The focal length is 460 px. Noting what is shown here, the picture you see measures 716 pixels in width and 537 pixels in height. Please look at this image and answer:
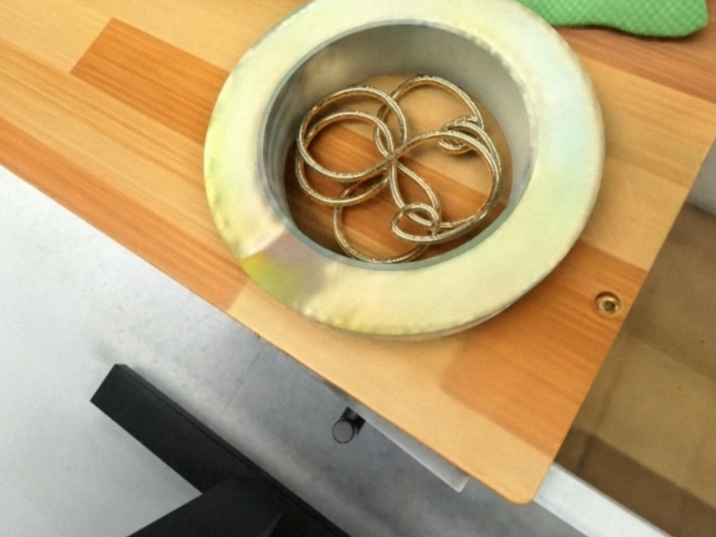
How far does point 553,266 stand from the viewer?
11.7 centimetres

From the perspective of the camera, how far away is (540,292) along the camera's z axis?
0.140 meters

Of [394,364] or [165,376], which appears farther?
[165,376]

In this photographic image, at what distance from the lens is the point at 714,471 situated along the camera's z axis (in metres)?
0.201

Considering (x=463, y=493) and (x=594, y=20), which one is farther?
(x=463, y=493)

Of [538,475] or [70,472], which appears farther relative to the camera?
[70,472]

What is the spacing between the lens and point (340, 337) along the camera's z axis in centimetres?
14.4

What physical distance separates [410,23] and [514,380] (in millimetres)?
111

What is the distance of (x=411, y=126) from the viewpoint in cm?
15.7

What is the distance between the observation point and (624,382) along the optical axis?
21.3 cm

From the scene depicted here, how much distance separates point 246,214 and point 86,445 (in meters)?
0.784

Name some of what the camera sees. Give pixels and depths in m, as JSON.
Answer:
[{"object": "curly gold wire", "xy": [476, 144], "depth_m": 0.140}]

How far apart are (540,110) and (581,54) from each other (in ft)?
0.159

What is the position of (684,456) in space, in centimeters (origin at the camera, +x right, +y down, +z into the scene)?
(13.8, 7.9, 20.3)

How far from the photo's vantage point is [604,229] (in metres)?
0.142

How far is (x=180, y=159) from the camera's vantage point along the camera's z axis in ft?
0.541

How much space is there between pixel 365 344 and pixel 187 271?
66mm

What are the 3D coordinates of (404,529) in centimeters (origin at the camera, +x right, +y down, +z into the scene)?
(6.3, 36.0, 65.4)
